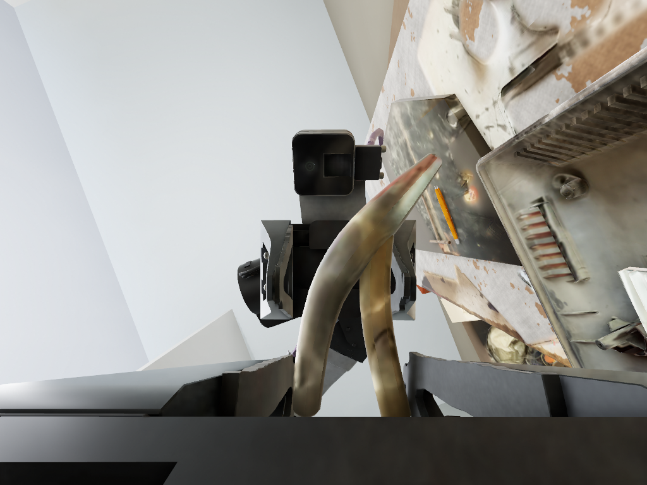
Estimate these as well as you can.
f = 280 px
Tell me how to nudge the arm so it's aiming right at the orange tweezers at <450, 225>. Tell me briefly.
19.9 cm right and 6.6 cm up should do it.
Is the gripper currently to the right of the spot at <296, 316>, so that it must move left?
yes
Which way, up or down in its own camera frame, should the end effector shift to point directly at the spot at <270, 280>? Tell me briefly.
Go up to aim at the spot at <270, 280>.
